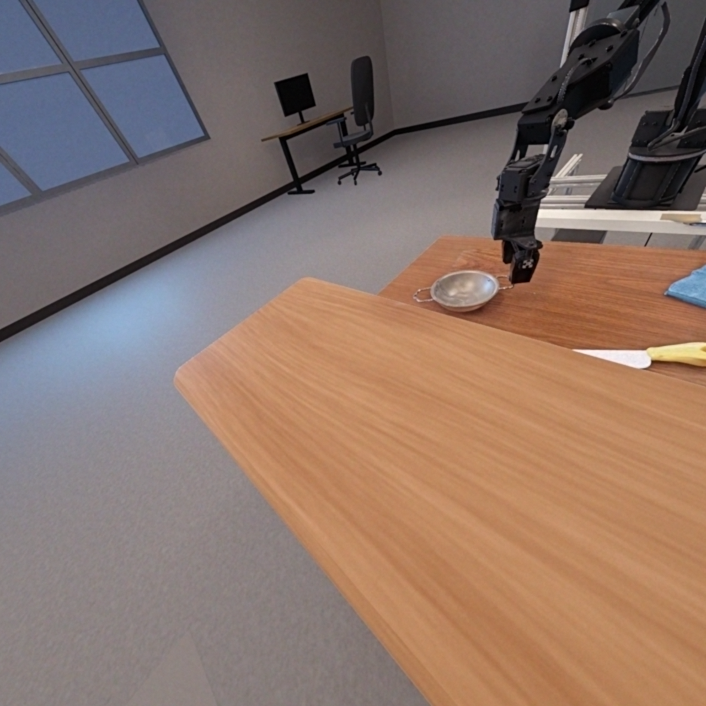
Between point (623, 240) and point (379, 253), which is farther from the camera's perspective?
point (379, 253)

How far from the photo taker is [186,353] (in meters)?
1.688

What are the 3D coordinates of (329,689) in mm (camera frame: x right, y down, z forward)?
(-51, 737, 582)

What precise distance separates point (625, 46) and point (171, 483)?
147.7cm

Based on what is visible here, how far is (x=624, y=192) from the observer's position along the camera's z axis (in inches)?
19.24

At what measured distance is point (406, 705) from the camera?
0.543 meters

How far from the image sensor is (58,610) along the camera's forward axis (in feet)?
2.718

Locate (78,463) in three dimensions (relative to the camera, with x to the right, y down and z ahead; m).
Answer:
(-1.289, 0.519, 1.249)

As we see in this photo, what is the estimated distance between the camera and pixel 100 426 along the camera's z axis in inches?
55.10

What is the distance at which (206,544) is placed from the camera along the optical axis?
856 mm

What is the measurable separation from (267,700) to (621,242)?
222.6 cm

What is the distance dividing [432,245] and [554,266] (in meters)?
0.242

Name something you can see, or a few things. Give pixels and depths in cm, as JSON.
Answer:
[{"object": "silver metal bowl", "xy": [460, 296], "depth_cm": 45.0}]

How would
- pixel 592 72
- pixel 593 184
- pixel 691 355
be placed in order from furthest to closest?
pixel 593 184 → pixel 691 355 → pixel 592 72

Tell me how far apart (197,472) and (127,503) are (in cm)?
28.8

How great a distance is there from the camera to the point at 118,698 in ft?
2.155

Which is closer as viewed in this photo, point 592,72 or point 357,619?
point 592,72

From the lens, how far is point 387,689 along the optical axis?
0.563 metres
